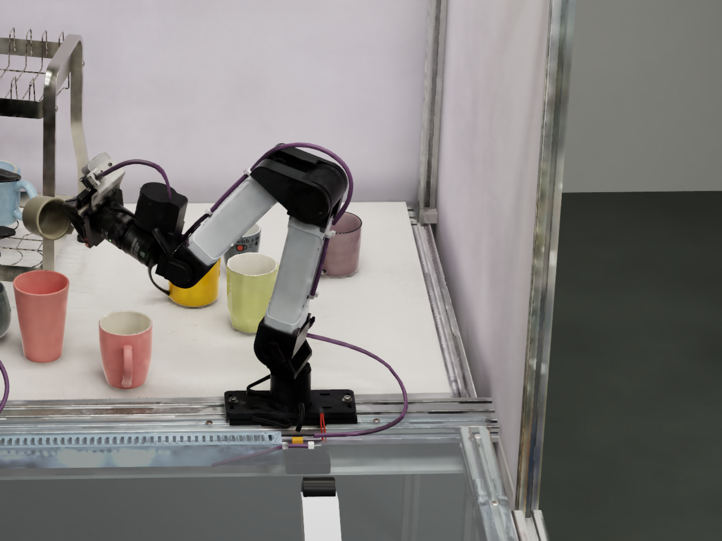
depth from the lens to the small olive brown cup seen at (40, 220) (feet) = 12.5
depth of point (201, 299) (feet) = 13.2
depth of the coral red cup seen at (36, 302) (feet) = 12.4
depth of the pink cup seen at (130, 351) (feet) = 12.2
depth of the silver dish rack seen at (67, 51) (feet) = 12.8
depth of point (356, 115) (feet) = 14.4
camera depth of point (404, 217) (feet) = 14.4
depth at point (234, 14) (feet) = 14.0
